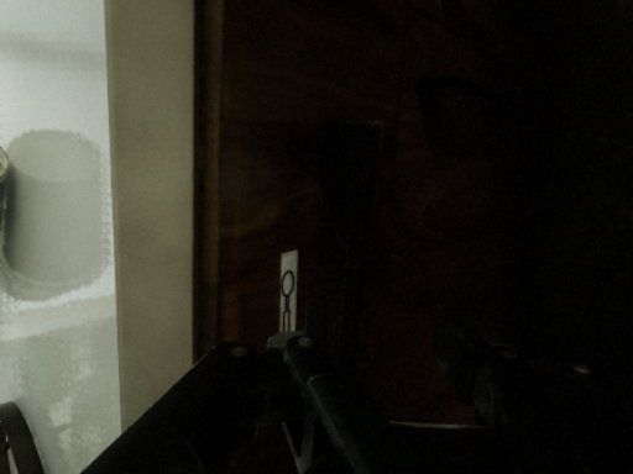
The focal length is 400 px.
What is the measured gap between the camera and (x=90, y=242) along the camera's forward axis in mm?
191

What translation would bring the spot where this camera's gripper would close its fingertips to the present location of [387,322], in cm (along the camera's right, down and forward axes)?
(4.2, 4.6, 21.2)

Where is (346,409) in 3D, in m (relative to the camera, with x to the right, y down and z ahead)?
(0.006, 0.036, 0.083)

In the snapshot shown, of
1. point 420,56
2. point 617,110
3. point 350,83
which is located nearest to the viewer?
point 350,83

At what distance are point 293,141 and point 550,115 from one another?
591 millimetres

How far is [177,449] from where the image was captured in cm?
7.5

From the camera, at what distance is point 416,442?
85 mm

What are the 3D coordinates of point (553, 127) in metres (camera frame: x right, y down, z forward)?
(0.393, -0.182, 0.665)

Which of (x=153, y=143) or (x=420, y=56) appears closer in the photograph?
(x=153, y=143)

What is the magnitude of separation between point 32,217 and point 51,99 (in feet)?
0.297

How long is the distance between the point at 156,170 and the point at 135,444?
128mm

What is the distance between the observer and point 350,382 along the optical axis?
92 mm

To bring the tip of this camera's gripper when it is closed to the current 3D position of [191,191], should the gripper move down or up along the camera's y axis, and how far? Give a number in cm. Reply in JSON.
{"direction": "up", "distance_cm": 5.6}

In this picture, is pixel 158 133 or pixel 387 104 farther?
pixel 387 104

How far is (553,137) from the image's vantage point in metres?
0.677

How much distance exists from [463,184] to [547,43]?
0.950 ft

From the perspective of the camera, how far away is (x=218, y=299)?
0.201 meters

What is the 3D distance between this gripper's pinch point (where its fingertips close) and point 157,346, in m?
0.108

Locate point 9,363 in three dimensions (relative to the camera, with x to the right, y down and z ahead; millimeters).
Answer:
(-286, 118, 374)

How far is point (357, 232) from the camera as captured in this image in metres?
0.224

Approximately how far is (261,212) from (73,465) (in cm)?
21.2

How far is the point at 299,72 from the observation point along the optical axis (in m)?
0.210

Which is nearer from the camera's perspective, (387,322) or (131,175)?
(131,175)

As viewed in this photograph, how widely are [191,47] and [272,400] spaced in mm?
152

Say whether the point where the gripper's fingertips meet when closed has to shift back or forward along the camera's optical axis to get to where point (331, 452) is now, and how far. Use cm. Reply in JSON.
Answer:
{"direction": "back", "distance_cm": 8.3}

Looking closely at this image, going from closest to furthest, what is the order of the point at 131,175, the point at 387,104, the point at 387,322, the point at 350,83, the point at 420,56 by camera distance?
the point at 131,175
the point at 350,83
the point at 387,104
the point at 420,56
the point at 387,322

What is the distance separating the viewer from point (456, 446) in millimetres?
85
